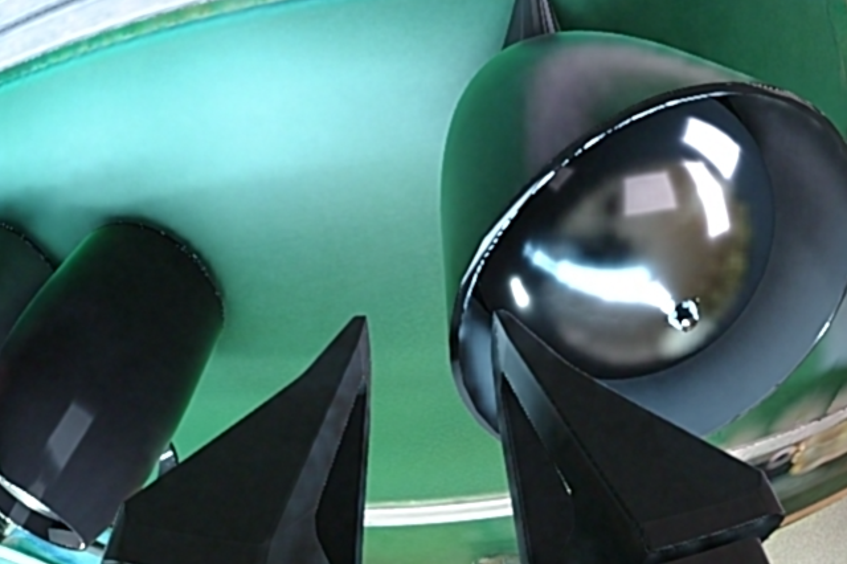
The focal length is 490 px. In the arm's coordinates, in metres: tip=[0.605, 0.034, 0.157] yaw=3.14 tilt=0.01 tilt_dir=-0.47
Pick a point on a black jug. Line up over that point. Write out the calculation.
Black jug: at (78, 436)
Where the gripper would land: (419, 112)
Error right in the picture ~ -0.168 m
Error up in the picture ~ -0.093 m
Picture right, in the arm's axes = (cos(yaw), sin(yaw)) = (cos(3.14), sin(3.14)) = (-1.000, 0.002)
Picture up, in the arm's axes = (-sin(yaw), cos(yaw)) = (-0.002, -1.000)
Move = error right * picture right + error up * picture up = -0.168 * (-1.000, 0.002) + (-0.093) * (-0.002, -1.000) = (0.168, 0.093) m
Target = tip + move = (0.605, 0.034) + (0.168, 0.093) = (0.773, 0.127) m
Distance to move = sqrt(0.168**2 + 0.093**2) = 0.192 m
Lined up already (within 0.02 m)? 0.192 >= 0.02, so no
